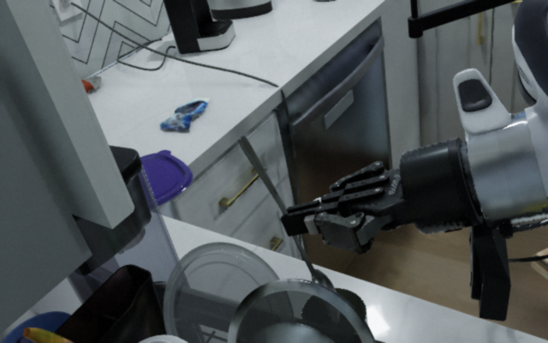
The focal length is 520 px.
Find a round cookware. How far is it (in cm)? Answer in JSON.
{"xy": [262, 309], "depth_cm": 49.1}
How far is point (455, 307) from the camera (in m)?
1.78
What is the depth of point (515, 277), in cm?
183.7
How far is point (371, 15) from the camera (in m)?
1.58
